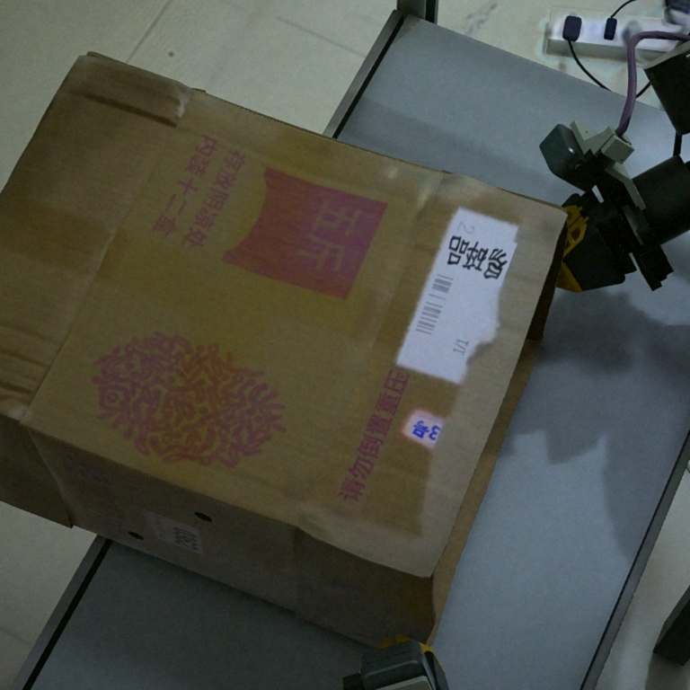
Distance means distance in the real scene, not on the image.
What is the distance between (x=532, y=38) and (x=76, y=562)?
104.8 cm

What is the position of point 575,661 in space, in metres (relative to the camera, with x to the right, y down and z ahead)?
(0.176, 0.242, 1.182)

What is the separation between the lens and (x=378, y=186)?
1125 millimetres

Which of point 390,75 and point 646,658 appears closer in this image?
point 390,75

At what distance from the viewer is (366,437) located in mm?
1043

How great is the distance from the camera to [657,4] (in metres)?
2.394

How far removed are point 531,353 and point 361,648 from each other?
0.930ft

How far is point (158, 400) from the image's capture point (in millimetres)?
1061

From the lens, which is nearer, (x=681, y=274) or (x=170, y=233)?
(x=170, y=233)

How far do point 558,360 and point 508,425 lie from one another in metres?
0.075

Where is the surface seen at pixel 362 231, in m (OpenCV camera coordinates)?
(0.013, -0.082, 1.110)

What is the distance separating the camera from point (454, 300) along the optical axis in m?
1.080

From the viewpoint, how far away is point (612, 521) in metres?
1.228

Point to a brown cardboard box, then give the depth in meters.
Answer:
(298,291), 1.094 meters

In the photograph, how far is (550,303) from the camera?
122.5cm

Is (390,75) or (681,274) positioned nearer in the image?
(681,274)

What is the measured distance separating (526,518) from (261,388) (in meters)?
0.284

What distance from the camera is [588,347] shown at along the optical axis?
1291 mm
